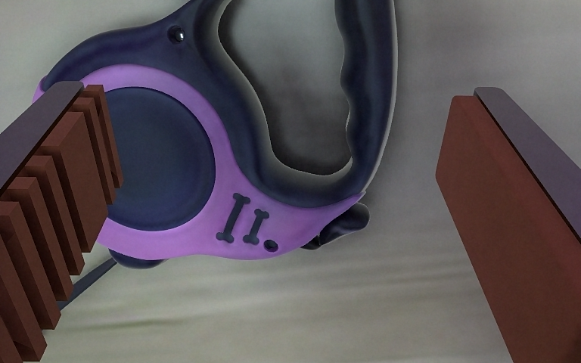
**Question:** How far away does the point at (270, 218) sit from the point where this was shot, in inches?
**Answer:** 6.4 inches

**Question:** Give the 3D distance separating the point at (270, 218) and the point at (263, 69). Use inches.
**Answer:** 2.1 inches

**Question:** What's the as-the-crow-flies distance from the point at (391, 192) to the point at (263, 189), in inches?
**Answer:** 2.1 inches

